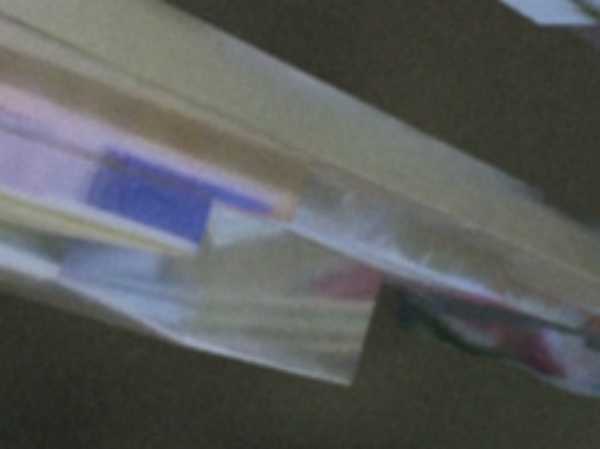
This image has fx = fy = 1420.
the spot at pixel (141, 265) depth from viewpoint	515 millimetres
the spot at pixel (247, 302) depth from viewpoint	535 millimetres
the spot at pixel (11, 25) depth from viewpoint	375 millimetres
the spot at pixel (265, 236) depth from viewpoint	536 millimetres
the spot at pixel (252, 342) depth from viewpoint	546 millimetres
